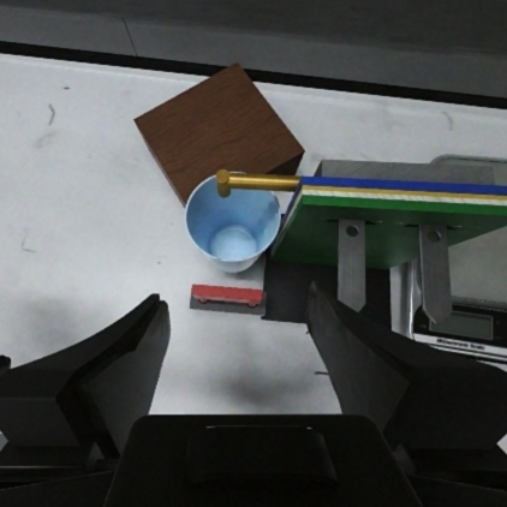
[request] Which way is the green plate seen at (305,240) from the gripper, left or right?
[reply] right
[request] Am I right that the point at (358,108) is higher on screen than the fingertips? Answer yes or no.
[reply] yes
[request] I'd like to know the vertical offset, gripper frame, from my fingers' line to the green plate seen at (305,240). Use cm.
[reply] up: 1.4 centimeters
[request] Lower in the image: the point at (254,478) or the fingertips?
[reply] the point at (254,478)
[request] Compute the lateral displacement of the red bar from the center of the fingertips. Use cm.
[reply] left: 1.3 centimeters
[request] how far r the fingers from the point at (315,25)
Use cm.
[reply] 30.0 centimeters
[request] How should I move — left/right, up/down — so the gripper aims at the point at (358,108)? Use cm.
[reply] right: 15.7 centimeters, up: 12.4 centimeters
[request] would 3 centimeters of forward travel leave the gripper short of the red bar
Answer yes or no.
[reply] yes
